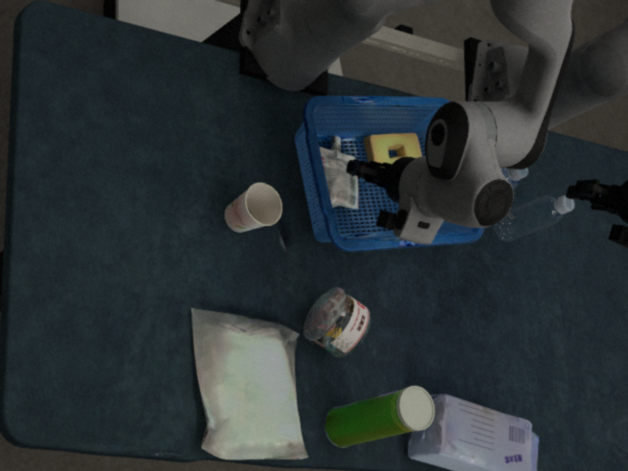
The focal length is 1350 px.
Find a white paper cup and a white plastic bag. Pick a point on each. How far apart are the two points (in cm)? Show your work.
White paper cup: at (262, 198), depth ≈ 218.5 cm
White plastic bag: at (257, 355), depth ≈ 211.9 cm
Difference across the image ≈ 25.1 cm
Depth difference = 218.5 - 211.9 = 6.6 cm
Total distance = sqrt(difference across the image^2 + depth difference^2) = sqrt(25.1^2 + 6.6^2) = 26.0 cm
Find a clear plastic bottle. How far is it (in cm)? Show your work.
Position in the image: (522, 227)
Edges: (522, 204), (533, 232)
Apparent span = sqrt((533 - 522)^2 + (232 - 204)^2) = 30 px
Actual span ≈ 5.4 cm
Depth = focal length * actual span / apparent span = 1350 * 5.4 / 30 = 243.0 cm
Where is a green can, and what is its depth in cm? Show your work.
Position in the image: (345, 428)
Edges: (360, 401), (370, 441)
Apparent span = sqrt((370 - 360)^2 + (441 - 401)^2) = 41 px
Actual span ≈ 6.6 cm
Depth = focal length * actual span / apparent span = 1350 * 6.6 / 41 = 217.3 cm
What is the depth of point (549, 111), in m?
1.948
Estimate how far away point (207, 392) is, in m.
2.077
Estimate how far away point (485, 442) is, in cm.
227.1
